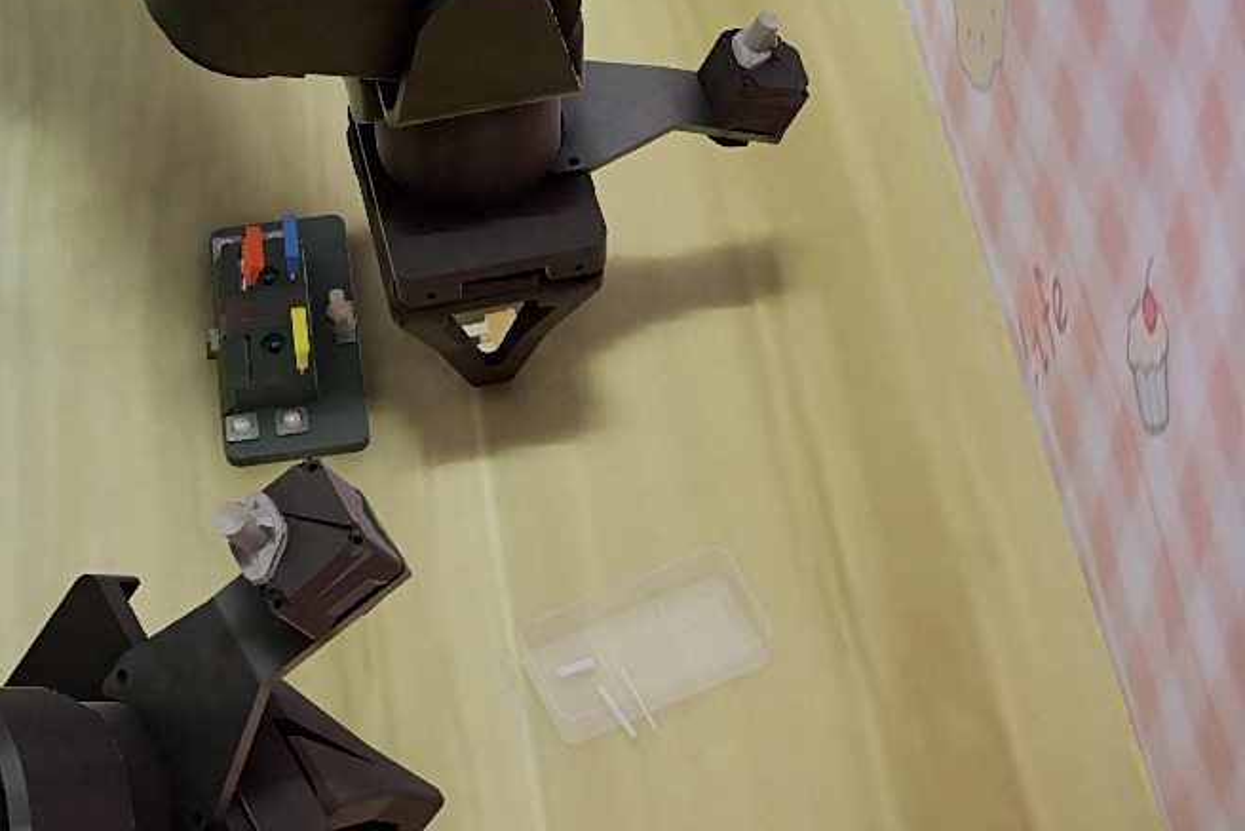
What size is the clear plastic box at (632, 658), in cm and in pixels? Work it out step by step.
Real span ≈ 7.4 cm
Endpoints: (539, 697), (760, 606)
Span in pixels = √((760 - 539)² + (697 - 606)²) = 239 px
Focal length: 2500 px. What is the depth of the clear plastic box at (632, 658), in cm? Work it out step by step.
Depth = focal length · real span / span in pixels = 2500 · 7.4 / 239 = 77.4 cm
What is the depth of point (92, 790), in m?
0.516
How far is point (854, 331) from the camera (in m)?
0.847
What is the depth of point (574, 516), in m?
0.805
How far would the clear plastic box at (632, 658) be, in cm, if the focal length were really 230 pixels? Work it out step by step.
Depth = focal length · real span / span in pixels = 230 · 7.4 / 239 = 7.1 cm
